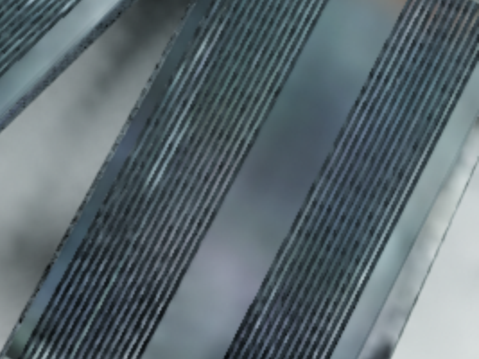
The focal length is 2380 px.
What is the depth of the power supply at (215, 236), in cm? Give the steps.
Real size ≈ 12.7 cm
Edge pixels: (97, 172), (374, 323)
Apparent size = √((374 - 97)² + (323 - 172)²) = 315 px
Distance = focal length × real size / apparent size = 2380 × 12.7 / 315 = 96.0 cm
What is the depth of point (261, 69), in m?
0.971
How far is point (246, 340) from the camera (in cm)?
94.6
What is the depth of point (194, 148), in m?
0.961
